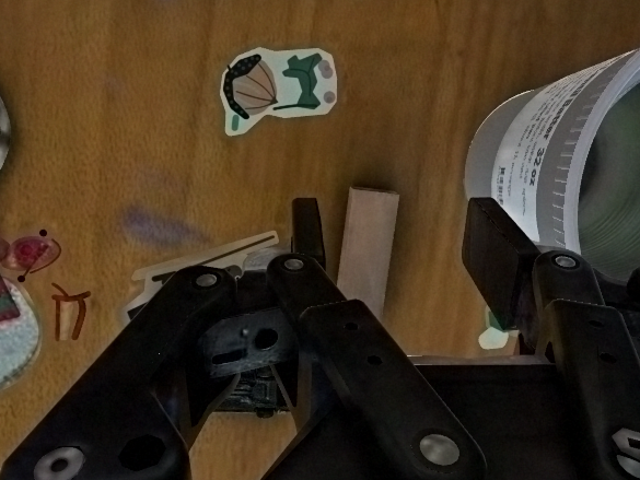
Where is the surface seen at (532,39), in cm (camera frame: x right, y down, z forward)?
(11.0, -10.5, 29.4)

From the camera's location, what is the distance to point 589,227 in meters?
0.29

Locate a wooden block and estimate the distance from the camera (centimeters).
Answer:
(371,215), 29.1 centimeters

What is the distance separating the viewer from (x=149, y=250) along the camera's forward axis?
0.988 feet

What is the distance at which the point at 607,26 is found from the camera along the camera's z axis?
296 mm

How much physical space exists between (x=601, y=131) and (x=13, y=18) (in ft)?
1.00

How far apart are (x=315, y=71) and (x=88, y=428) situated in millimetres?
241

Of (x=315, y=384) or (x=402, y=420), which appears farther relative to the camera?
(x=315, y=384)

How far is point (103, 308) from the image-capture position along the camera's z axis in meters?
0.31

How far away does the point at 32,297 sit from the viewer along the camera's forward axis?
0.30 meters

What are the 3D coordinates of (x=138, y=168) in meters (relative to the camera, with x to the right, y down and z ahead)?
(-0.096, -0.038, 0.292)

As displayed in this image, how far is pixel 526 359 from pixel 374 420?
3.8 centimetres

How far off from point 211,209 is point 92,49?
0.10 metres

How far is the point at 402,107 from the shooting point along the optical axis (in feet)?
0.97

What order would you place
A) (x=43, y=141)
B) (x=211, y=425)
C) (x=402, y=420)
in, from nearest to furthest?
(x=402, y=420) → (x=43, y=141) → (x=211, y=425)

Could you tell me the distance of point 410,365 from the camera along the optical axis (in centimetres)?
8.7

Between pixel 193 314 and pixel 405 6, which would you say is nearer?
pixel 193 314

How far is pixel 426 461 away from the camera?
7.1cm
